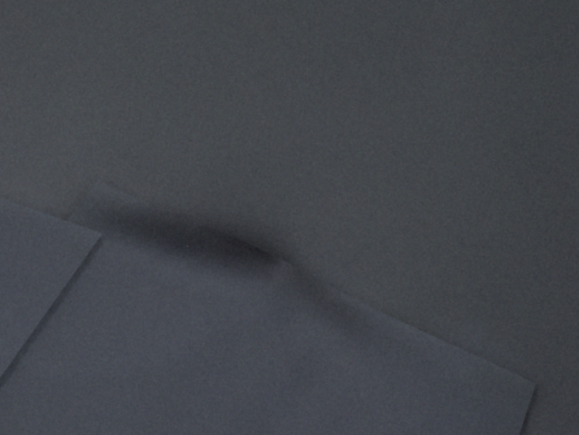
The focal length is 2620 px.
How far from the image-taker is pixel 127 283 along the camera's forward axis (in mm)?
1467

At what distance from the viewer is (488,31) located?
1.55m

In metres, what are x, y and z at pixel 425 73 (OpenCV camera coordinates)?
(0.079, -0.084, 1.540)

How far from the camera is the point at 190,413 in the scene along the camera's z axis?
4.609 feet

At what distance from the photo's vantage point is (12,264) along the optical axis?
148.7 centimetres

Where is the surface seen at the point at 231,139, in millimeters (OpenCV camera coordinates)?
(-34, -45, 1529)

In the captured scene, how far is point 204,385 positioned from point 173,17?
281mm

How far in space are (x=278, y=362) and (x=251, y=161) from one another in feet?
0.49

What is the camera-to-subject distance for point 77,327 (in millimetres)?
1454

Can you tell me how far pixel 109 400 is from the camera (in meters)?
1.42

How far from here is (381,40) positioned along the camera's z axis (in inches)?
61.48

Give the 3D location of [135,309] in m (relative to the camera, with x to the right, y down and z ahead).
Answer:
(-0.085, 0.051, 1.454)

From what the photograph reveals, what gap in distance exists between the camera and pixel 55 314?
57.56 inches

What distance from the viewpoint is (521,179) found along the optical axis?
4.856ft

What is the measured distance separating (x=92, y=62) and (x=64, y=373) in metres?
0.23
